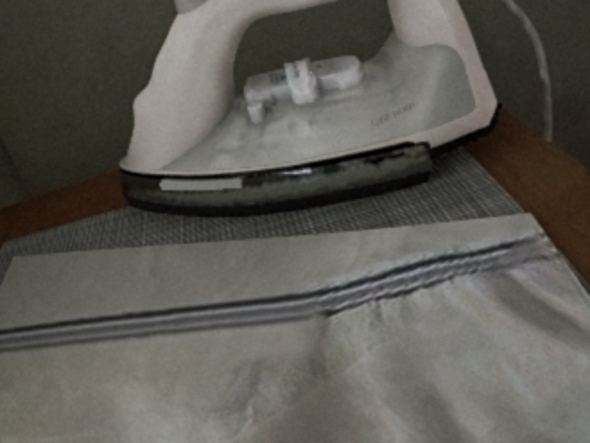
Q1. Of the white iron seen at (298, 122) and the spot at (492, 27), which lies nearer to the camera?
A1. the white iron seen at (298, 122)

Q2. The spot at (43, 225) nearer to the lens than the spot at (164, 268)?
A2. no

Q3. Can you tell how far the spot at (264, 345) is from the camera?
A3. roughly 0.229 m

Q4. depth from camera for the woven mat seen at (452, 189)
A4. roughly 0.298 m

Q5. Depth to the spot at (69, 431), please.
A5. roughly 0.203 m

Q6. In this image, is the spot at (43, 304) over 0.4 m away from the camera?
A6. no

